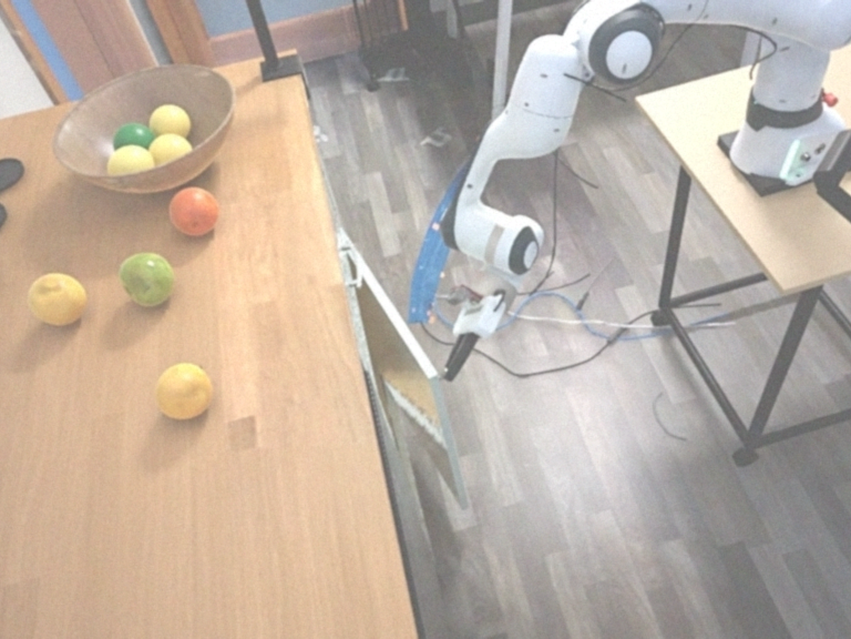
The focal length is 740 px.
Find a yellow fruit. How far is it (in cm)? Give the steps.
Location: (190, 387)
Edges: (155, 391), (211, 391)
Span in the image = 211 - 155 = 56 px
Physical span ~ 7.4 cm
Distance = focal length * physical span / span in the image = 740 * 7.4 / 56 = 97.8 cm
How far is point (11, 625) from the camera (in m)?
0.893
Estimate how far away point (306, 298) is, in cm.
117.8
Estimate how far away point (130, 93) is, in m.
1.457
